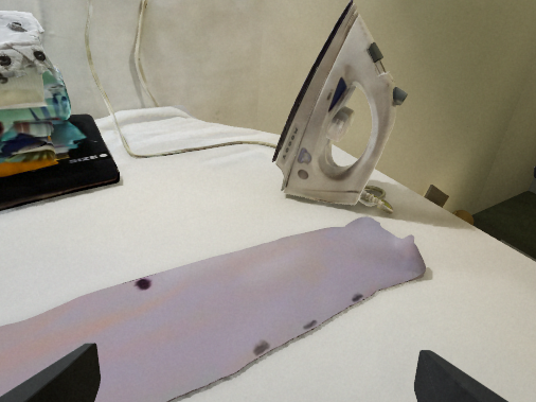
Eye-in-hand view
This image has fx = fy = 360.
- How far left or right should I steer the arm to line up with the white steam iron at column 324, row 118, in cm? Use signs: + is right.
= 8.1
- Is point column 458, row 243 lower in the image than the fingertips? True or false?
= false
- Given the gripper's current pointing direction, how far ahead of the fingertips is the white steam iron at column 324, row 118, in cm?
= 35.8
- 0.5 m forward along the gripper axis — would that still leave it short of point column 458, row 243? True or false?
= false
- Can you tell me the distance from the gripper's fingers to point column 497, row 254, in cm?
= 43.7
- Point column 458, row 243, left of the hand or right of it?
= right
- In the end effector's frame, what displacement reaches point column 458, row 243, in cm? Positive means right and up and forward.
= 24.6, -13.3, 31.7
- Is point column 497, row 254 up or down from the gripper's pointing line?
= down
